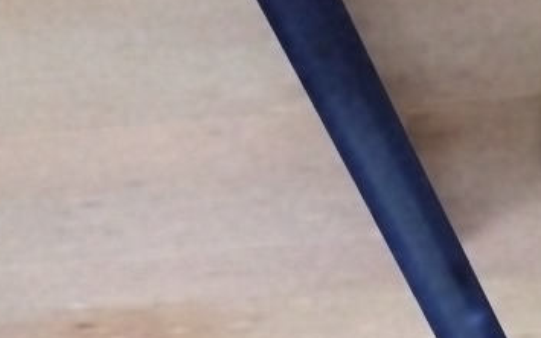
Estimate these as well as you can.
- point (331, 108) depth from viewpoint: 23 centimeters
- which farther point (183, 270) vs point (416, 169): point (183, 270)
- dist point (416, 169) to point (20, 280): 25 centimeters
